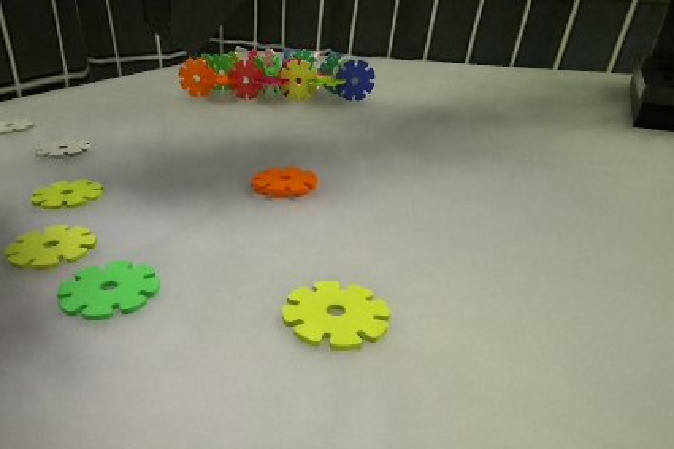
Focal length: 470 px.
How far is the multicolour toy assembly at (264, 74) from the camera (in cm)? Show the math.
Physical size ≈ 16.5 cm
Endpoints: (177, 73), (374, 76)
Apparent size = sqrt((374 - 177)^2 + (76 - 73)^2) = 197 px
Depth = focal length * physical size / apparent size = 470 * 16.5 / 197 = 39.4 cm
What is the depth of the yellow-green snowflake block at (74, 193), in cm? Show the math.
Physical size ≈ 3.2 cm
Endpoints: (30, 197), (102, 191)
Apparent size = sqrt((102 - 30)^2 + (197 - 191)^2) = 72 px
Depth = focal length * physical size / apparent size = 470 * 3.2 / 72 = 20.9 cm
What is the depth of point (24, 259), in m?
0.169
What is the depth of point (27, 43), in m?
0.416
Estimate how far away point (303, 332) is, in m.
0.133
